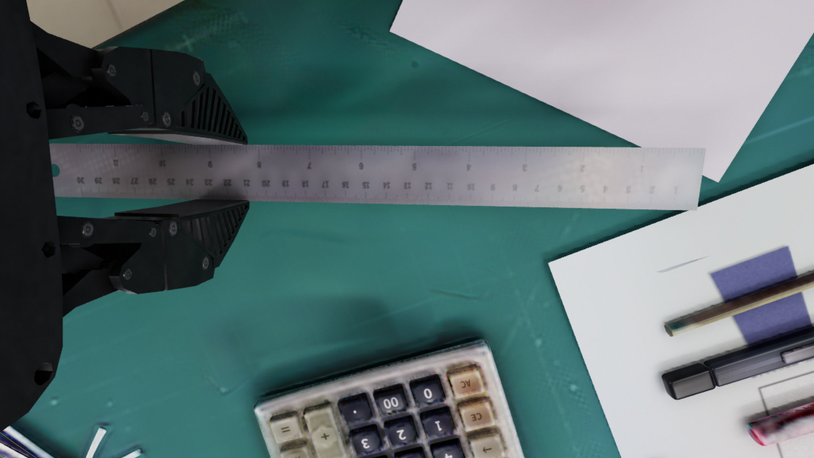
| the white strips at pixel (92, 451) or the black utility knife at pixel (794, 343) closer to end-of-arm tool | the white strips |
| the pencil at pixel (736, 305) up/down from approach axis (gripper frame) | down by 7.4 cm |
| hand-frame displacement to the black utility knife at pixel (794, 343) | right by 31.1 cm, down by 9.5 cm, forward by 3.9 cm |
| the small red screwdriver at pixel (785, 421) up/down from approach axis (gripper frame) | down by 14.2 cm |
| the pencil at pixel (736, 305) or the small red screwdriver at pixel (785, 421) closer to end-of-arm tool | the pencil |
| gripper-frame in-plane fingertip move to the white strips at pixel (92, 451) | left by 12.9 cm, down by 20.0 cm |
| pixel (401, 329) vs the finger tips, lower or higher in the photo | lower |
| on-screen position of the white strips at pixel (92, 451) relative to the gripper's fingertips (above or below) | below |
